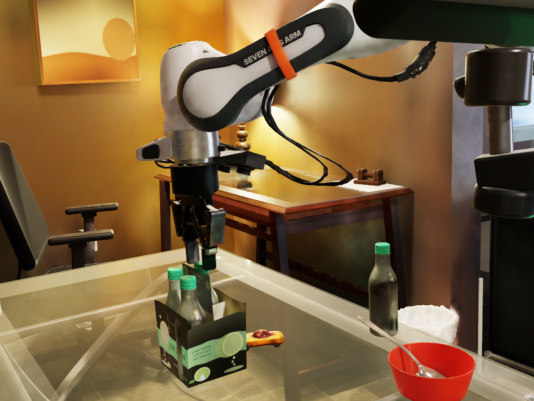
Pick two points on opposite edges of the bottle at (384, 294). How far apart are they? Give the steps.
True span ≈ 4.9 cm
Opposite edges: (368, 294), (397, 294)
Span in pixels = 397 − 368 = 29 px
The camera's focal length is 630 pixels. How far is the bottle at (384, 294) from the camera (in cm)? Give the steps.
Depth = focal length × true span ÷ span in pixels = 630 × 4.9 ÷ 29 = 106.4 cm
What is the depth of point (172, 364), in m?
1.015
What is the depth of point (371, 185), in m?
2.639
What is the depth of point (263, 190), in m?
2.673
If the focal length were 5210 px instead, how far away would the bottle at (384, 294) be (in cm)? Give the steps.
Depth = focal length × true span ÷ span in pixels = 5210 × 4.9 ÷ 29 = 880.3 cm
